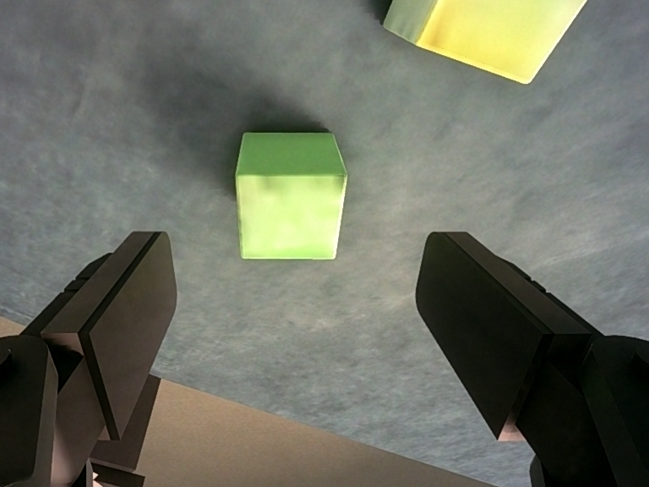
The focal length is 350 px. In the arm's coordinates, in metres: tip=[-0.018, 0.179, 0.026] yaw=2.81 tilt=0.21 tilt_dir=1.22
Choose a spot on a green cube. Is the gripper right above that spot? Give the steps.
Green cube: pixel (280, 166)
Where the gripper would land: (292, 192)
Error right in the picture: about -0.004 m
Error up in the picture: about 0.007 m
Picture right, in the arm's axes = (cos(yaw), sin(yaw)) = (cos(2.81), sin(2.81)) = (-0.946, 0.326)
Picture up, in the arm's axes = (-sin(yaw), cos(yaw)) = (-0.326, -0.946)
Move = error right * picture right + error up * picture up = -0.004 * (-0.946, 0.326) + 0.007 * (-0.326, -0.946) = (0.002, -0.008) m
Target = tip + move = (-0.018, 0.179) + (0.002, -0.008) = (-0.016, 0.171) m
Distance to move = sqrt(0.002^2 + (-0.008)^2) = 0.008 m
Lined up (within 0.02 m)? 0.008 < 0.02, so yes
